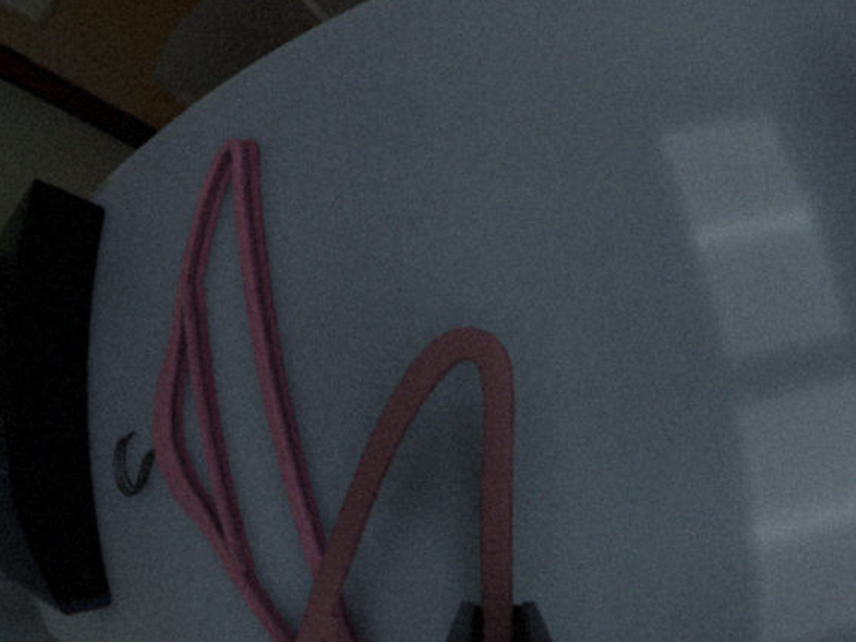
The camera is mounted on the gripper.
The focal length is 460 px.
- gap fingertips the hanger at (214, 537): 0.21 m
